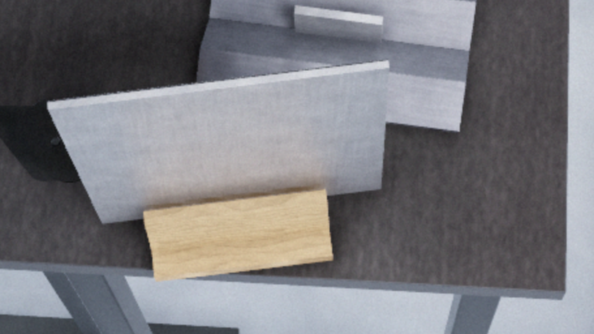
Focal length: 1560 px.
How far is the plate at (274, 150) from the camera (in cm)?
86.4
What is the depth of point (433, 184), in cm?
98.0
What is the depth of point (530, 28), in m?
1.012
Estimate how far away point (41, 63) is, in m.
1.011
